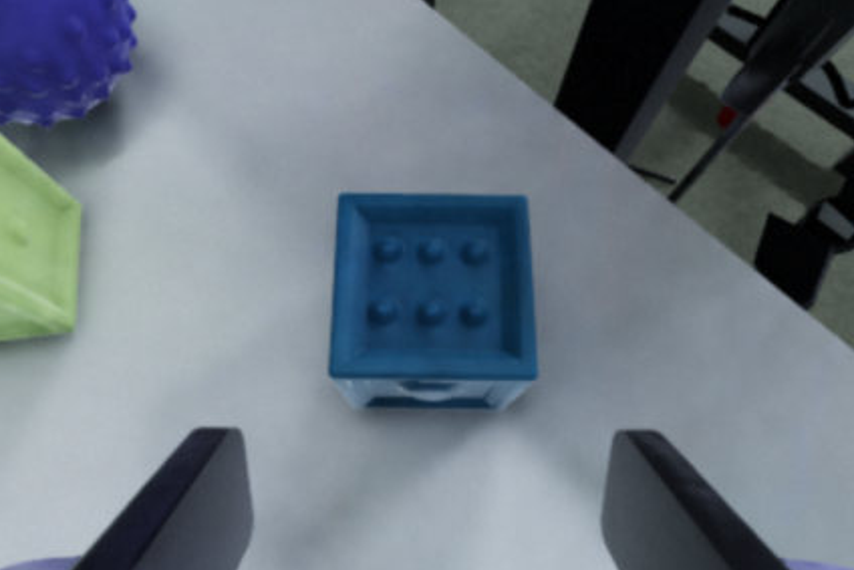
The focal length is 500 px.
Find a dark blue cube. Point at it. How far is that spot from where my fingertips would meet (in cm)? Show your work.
Where the fingertips would meet: pixel (425, 459), depth: about 8.9 cm
Dark blue cube: pixel (432, 274), depth: about 13.8 cm
Forward = object depth - fingertip depth = 13.8 - 8.9 = 4.9 cm
Right of the fingertips: about 0.2 cm
Down from the fingertips: about -4.0 cm
Distance = sqrt(forward^2 + right^2 + down^2) = sqrt(4.9^2 + 0.2^2 + (-4.0)^2) = 6.3 cm
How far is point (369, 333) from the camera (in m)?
0.134
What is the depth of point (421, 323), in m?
0.134
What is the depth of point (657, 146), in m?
0.956
